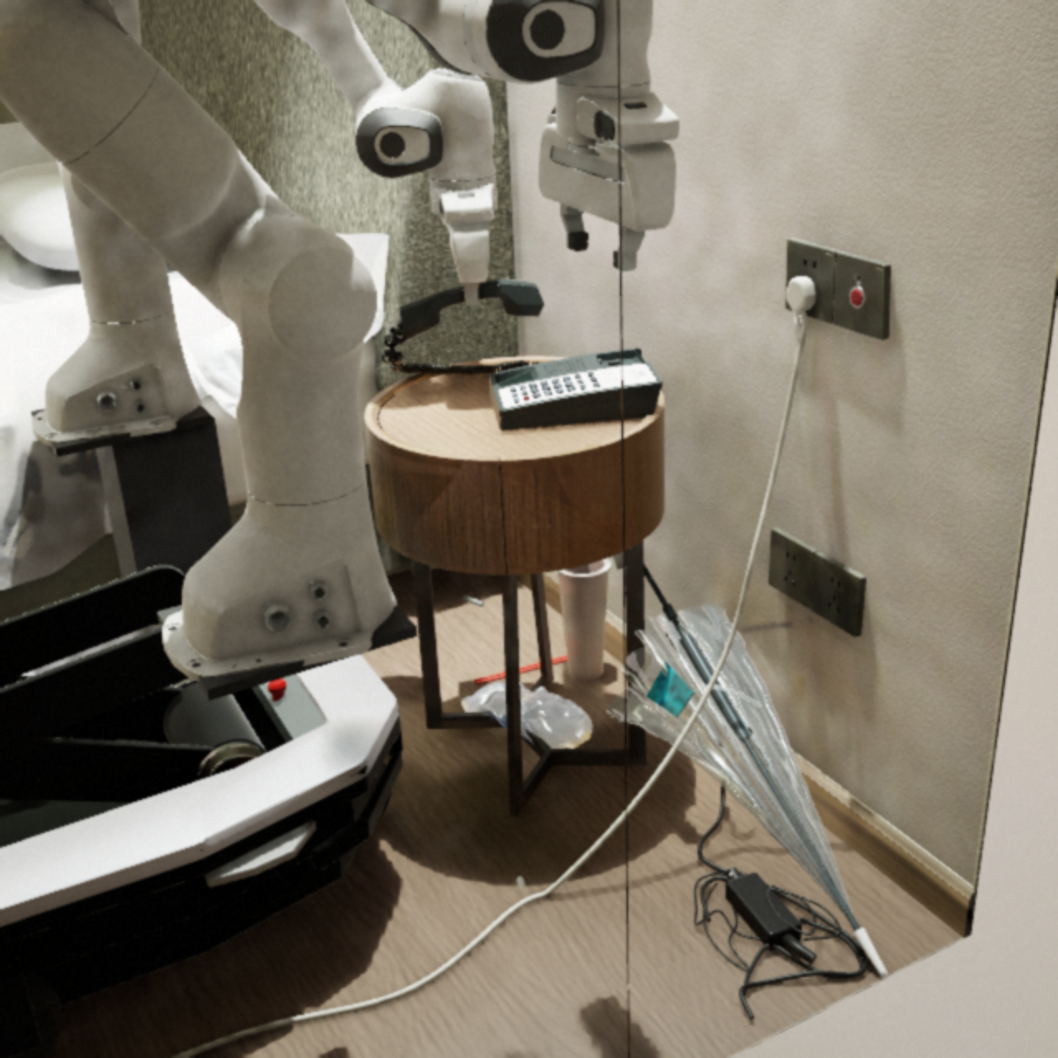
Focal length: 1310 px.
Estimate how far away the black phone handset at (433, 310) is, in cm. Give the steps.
Actual size ≈ 9.2 cm
Edges: (401, 323), (464, 298)
Size in pixels = sqrt((464 - 401)^2 + (323 - 298)^2) = 68 px
Distance from the camera = focal length * actual size / size in pixels = 1310 * 9.2 / 68 = 177.2 cm
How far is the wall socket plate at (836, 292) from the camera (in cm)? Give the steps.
Actual size ≈ 8.6 cm
Edges: (829, 322), (848, 253)
Size in pixels = sqrt((848 - 829)^2 + (322 - 253)^2) = 72 px
Distance from the camera = focal length * actual size / size in pixels = 1310 * 8.6 / 72 = 156.5 cm
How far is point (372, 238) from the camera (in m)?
2.144
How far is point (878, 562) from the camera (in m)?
1.571
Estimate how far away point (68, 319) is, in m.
2.029
